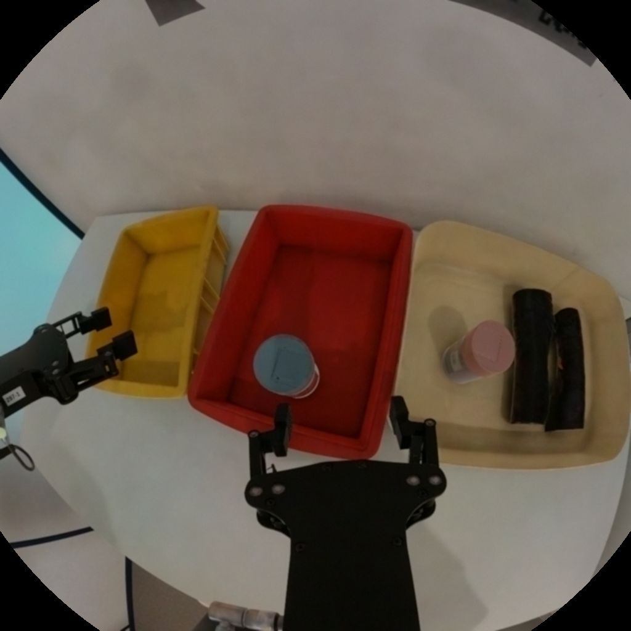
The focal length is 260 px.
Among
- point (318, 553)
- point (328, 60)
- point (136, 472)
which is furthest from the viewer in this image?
point (136, 472)

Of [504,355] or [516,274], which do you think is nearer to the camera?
[504,355]

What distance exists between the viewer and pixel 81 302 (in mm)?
374

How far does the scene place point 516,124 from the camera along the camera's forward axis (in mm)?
152

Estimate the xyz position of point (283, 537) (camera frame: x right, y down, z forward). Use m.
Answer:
(-0.036, 0.252, 0.223)

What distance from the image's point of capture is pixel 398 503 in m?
0.09

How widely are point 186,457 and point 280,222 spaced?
31.7cm

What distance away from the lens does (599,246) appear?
0.22m

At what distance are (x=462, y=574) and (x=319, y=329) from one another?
0.38 m

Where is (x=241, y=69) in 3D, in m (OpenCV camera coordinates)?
(-0.073, -0.242, 0.172)

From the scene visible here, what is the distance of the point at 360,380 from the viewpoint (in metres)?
0.28

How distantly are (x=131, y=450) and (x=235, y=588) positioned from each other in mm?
235

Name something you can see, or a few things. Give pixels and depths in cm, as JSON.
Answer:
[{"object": "black garbage bag roll", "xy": [570, 326], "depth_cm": 23.1}, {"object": "pink cap", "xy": [492, 358], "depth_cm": 19.4}, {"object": "blue cap", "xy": [285, 362], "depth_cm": 21.2}, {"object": "jar", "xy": [456, 363], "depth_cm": 23.6}]

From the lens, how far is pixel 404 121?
0.20 meters

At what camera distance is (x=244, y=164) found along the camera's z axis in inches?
11.86

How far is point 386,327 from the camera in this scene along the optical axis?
26.4 cm

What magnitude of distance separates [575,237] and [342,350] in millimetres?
377

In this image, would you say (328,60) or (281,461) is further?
(281,461)
